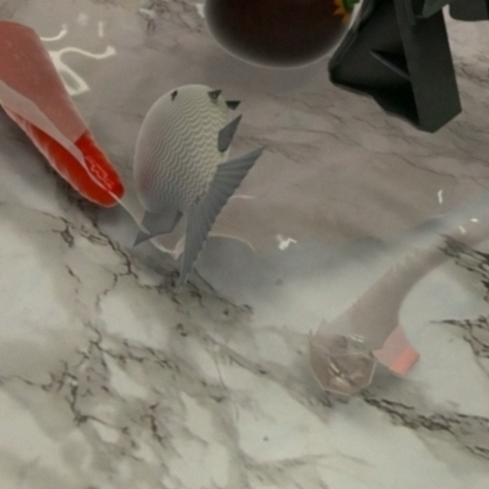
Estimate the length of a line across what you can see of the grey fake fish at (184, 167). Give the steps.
Physical span ≈ 7.6 cm
Endpoints: (138, 244), (225, 100)
Span in the image = √((225 - 138)² + (244 - 100)²) = 168 px
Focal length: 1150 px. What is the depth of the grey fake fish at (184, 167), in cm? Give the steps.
Depth = focal length × physical span / span in the image = 1150 × 7.6 / 168 = 52.0 cm
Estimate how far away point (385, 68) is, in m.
0.514
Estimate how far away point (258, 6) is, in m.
0.612
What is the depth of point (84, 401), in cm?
46.4
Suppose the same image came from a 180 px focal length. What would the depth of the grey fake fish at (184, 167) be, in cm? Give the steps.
Depth = focal length × physical span / span in the image = 180 × 7.6 / 168 = 8.1 cm
